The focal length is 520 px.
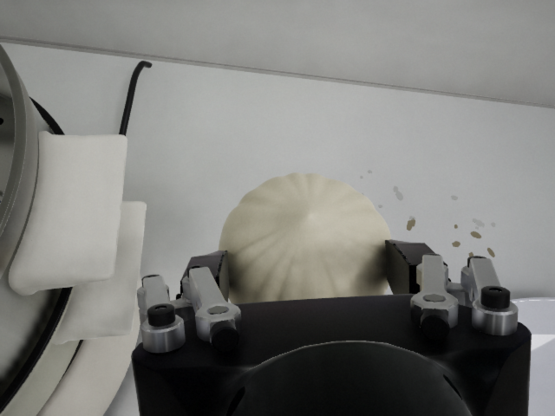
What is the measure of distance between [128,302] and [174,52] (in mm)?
340

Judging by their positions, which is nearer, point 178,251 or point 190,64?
point 178,251

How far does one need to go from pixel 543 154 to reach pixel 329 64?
0.219 meters

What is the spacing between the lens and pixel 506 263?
1.395 feet

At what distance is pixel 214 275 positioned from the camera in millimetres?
178

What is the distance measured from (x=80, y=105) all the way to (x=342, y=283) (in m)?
0.419

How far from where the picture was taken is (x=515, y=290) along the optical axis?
414 mm

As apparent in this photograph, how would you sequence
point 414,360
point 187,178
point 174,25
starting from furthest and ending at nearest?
point 174,25 → point 187,178 → point 414,360

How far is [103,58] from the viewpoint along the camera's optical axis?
1.832 feet

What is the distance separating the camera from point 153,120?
0.514 m

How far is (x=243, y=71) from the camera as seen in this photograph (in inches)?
21.33

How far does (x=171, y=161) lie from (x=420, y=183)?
231 mm

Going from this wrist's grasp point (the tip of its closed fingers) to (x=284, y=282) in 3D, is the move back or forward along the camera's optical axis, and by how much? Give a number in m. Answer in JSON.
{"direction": "back", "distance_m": 0.039}

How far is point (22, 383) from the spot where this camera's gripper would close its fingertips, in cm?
14.8

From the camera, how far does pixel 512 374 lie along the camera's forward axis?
0.371ft

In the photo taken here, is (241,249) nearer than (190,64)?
Yes

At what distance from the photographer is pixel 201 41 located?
524 millimetres

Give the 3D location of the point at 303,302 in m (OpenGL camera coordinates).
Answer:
(0.007, -0.026, -0.143)

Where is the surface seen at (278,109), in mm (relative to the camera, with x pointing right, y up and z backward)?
(1, 98, -515)

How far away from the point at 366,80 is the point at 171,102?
0.653 feet

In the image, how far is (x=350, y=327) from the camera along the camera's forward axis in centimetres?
12.7

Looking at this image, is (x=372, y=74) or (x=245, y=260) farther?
(x=372, y=74)

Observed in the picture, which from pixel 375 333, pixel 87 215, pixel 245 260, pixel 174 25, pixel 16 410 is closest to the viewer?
pixel 375 333

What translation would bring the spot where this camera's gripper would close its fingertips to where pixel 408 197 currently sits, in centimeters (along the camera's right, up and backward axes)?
(10.4, 2.9, -22.1)

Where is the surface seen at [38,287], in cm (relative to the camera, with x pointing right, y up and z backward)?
(-10.7, -3.6, -23.2)

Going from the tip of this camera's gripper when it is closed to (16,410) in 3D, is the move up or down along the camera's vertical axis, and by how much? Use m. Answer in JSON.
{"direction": "down", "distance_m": 0.087}

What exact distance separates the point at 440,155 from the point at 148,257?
0.918ft
